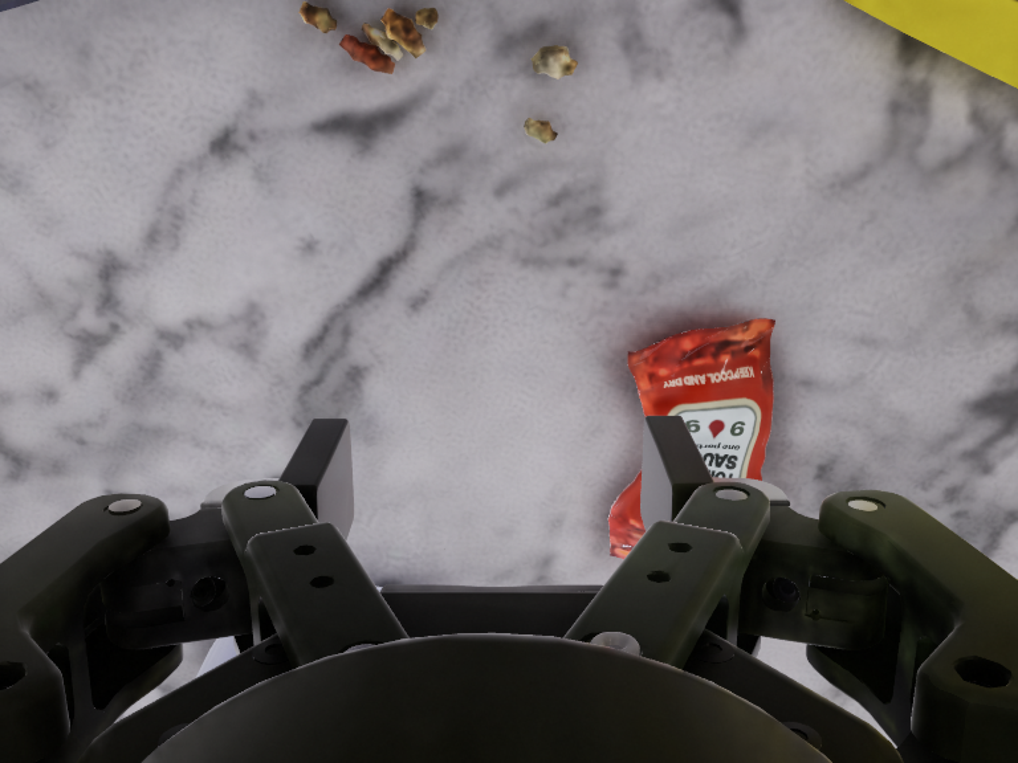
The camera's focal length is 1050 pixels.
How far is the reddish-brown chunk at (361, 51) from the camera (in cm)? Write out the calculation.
Real span ≈ 1.2 cm
Opposite edges: (340, 41), (394, 68)
Apparent span = √((394 - 340)² + (68 - 41)²) = 60 px
Distance = focal length × real span / apparent span = 1050 × 1.2 / 60 = 21.0 cm
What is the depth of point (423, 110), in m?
0.23
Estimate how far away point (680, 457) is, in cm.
18.1
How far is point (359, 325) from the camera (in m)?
0.25
